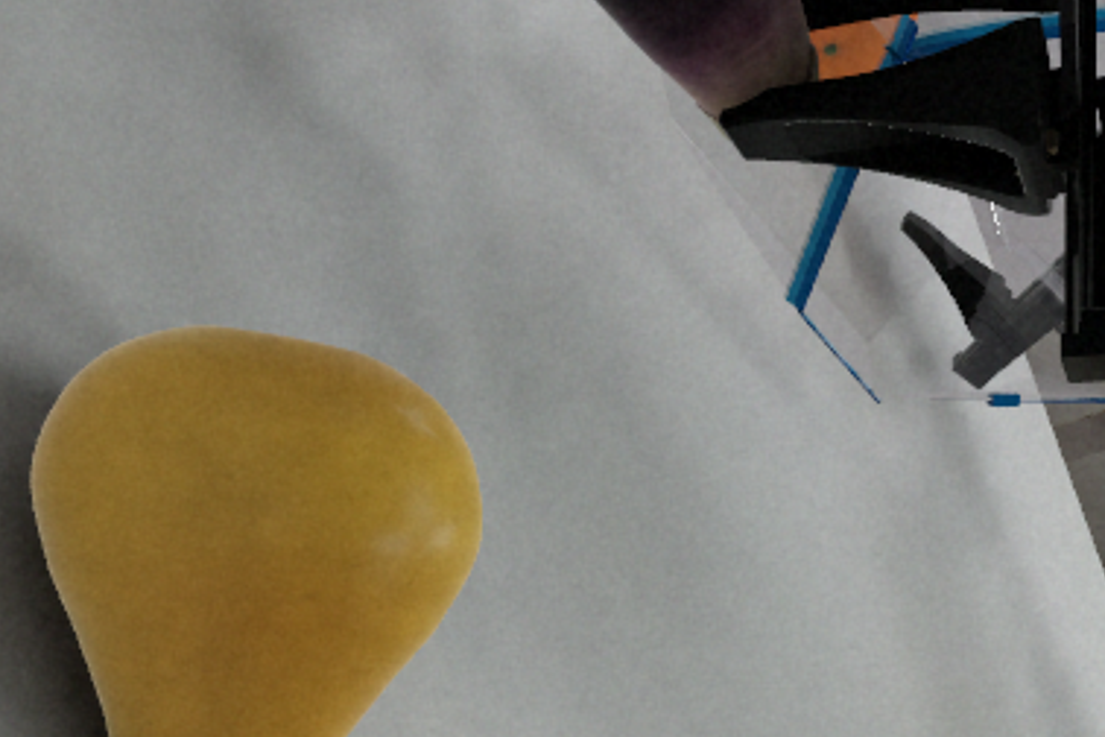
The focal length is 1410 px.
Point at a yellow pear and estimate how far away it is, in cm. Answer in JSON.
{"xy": [238, 478], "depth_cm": 20.4}
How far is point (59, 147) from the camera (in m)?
0.284
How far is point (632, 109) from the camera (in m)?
0.543
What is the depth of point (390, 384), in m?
0.222
